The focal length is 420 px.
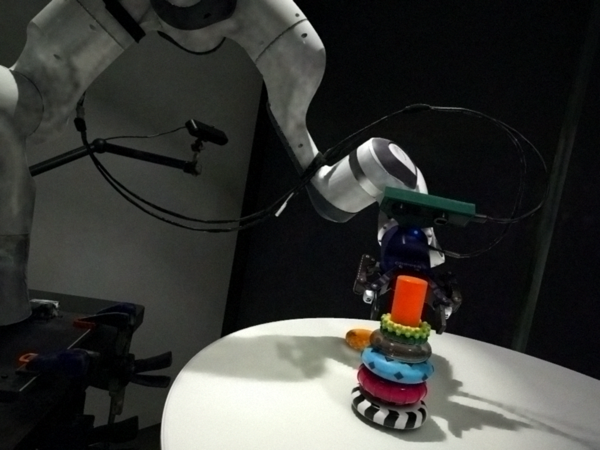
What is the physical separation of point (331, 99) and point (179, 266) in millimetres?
1131

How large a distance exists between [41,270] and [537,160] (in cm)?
190.0

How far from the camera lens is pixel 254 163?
2.349m

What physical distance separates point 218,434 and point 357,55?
1.885m

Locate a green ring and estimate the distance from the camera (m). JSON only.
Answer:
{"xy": [393, 326], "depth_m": 0.554}

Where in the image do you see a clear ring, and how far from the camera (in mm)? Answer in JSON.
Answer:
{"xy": [379, 345], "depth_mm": 555}

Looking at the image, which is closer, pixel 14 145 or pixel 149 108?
pixel 14 145

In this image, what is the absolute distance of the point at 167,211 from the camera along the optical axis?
2.201ft

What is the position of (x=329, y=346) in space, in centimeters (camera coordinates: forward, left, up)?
(80.9, -5.6, -23.3)

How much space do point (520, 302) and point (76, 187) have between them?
5.712 feet

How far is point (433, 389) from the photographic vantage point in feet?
2.271

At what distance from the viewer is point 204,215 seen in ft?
7.154

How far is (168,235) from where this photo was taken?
2.047m

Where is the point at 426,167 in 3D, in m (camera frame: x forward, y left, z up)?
(1.736, -0.522, 0.235)

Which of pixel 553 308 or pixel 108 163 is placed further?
pixel 108 163

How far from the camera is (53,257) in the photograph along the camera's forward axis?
1.686m

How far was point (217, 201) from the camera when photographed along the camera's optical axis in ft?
7.286

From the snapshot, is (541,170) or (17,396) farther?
(541,170)

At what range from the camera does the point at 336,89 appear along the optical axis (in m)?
2.076

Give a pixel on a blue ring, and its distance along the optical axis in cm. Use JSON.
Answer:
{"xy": [399, 375], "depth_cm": 53.2}
